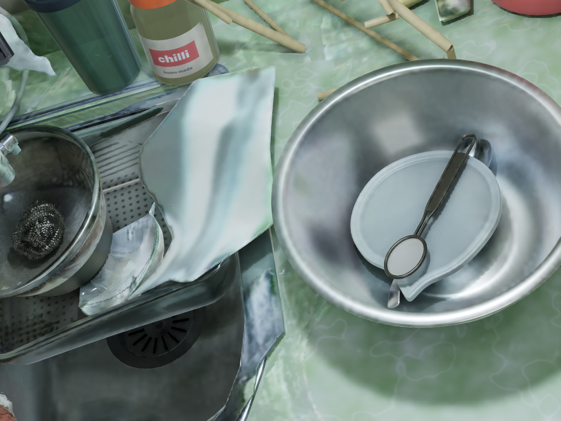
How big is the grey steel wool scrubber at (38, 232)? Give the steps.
True size ≈ 5.8 cm
Edges: (28, 258), (50, 203)
Size in the image = sqrt((50 - 28)^2 + (258 - 203)^2) = 59 px
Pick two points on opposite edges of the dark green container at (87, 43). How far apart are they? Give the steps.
True size ≈ 6.8 cm
Edges: (67, 58), (123, 18)
Size in the image = sqrt((123 - 67)^2 + (58 - 18)^2) = 69 px
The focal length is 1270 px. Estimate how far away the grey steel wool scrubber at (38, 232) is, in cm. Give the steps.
Distance from the camera = focal length * true size / size in the image = 1270 * 5.8 / 59 = 124.8 cm
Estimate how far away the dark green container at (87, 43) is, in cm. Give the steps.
Distance from the camera = focal length * true size / size in the image = 1270 * 6.8 / 69 = 125.2 cm
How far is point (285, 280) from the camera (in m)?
1.121
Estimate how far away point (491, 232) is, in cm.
105.3
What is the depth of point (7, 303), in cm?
126.5
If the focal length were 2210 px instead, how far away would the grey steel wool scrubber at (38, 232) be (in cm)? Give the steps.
Distance from the camera = focal length * true size / size in the image = 2210 * 5.8 / 59 = 217.3 cm
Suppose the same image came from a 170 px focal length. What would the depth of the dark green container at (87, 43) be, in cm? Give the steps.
Distance from the camera = focal length * true size / size in the image = 170 * 6.8 / 69 = 16.8 cm
